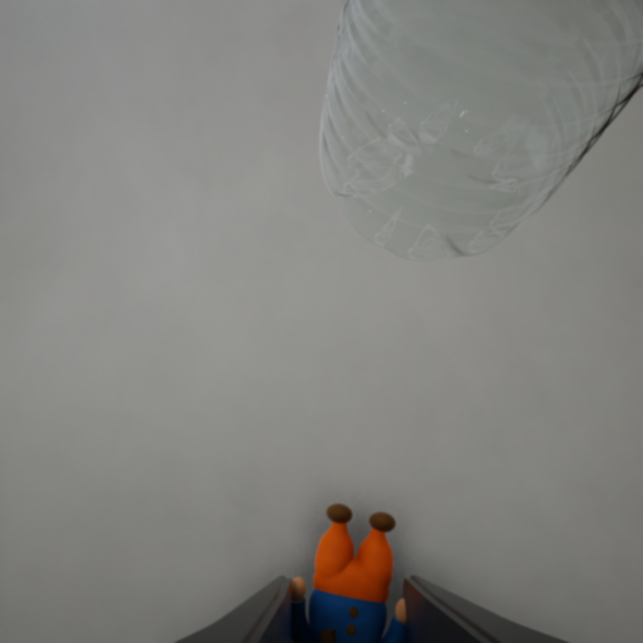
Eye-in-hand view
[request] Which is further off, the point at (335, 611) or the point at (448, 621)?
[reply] The point at (335, 611)
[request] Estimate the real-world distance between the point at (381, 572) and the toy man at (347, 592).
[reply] Roughly 0.7 centimeters
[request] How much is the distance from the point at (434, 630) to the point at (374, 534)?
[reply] Roughly 2.8 centimeters
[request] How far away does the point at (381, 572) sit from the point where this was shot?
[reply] Roughly 9.0 centimeters
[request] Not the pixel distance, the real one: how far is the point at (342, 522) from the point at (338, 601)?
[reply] Roughly 1.3 centimeters
